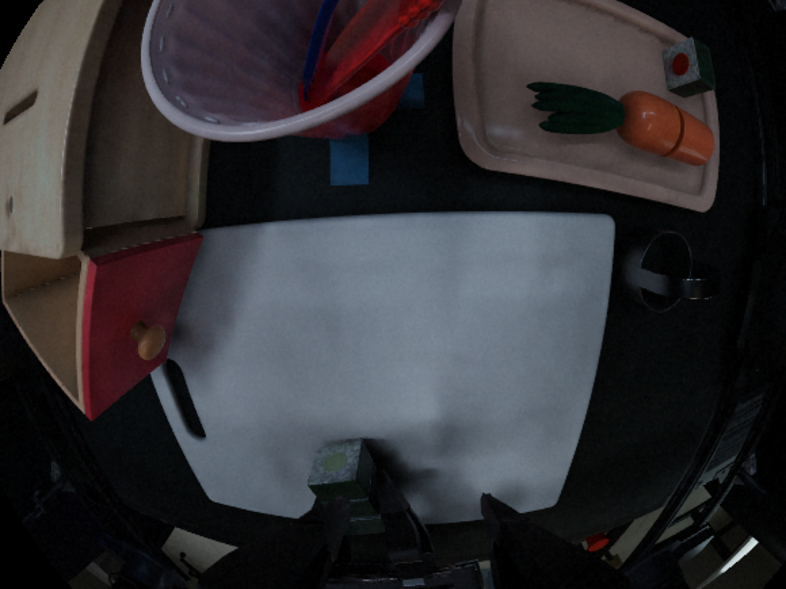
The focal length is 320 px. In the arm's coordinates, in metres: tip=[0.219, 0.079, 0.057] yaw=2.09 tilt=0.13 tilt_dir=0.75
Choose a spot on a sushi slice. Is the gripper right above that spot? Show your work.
Sushi slice: at (324, 481)
Spot straight below the gripper: (412, 394)
Gap right in the image ≈ -0.057 m
Gap up in the image ≈ -0.043 m
Image right, in the arm's axes = (cos(yaw), sin(yaw)) = (cos(2.09), sin(2.09)) = (-0.496, 0.868)
Image up, in the arm's axes = (-sin(yaw), cos(yaw)) = (-0.868, -0.496)
Move = gap right × image right + gap up × image up = -0.057 × (-0.496, 0.868) + (-0.043) × (-0.868, -0.496) = (0.066, -0.028) m
Target = tip + move = (0.219, 0.079) + (0.066, -0.028) = (0.285, 0.051) m
Distance to move = √(0.066² + (-0.028)²) = 0.072 m
Lined up (within 0.02 m)? 0.072 ≥ 0.02, so no
